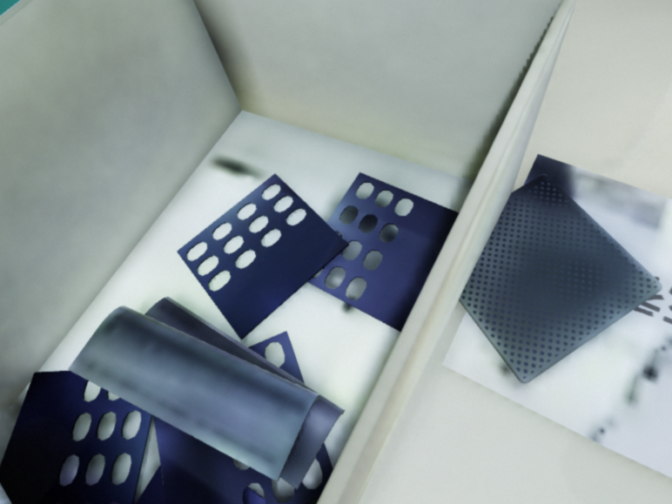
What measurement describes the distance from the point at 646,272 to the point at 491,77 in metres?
0.082

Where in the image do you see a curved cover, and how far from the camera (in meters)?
(267, 409), 0.113 meters

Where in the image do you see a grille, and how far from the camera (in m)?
[567,256], 0.132 m

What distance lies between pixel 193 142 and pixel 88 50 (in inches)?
1.99

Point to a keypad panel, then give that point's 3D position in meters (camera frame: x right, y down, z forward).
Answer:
[414,233], at (0.028, -0.007, 0.141)

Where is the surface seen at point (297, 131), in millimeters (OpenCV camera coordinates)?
(-15, -51, 171)

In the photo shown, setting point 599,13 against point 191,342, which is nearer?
point 191,342

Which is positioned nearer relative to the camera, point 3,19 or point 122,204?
point 3,19

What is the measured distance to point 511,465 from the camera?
0.116m

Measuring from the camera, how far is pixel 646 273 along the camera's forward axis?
125 mm

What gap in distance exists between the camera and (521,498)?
0.370ft

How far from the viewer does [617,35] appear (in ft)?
0.559

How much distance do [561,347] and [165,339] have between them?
0.387 feet

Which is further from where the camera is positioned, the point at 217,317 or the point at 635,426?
the point at 217,317

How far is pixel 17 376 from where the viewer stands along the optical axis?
14.2 centimetres

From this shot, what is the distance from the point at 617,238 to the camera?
0.439 feet

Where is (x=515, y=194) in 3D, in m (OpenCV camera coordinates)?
(0.066, -0.021, 0.144)

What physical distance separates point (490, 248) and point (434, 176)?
3.4 cm

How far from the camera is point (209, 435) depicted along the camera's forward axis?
0.112m

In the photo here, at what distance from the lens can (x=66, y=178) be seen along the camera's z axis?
0.129 metres
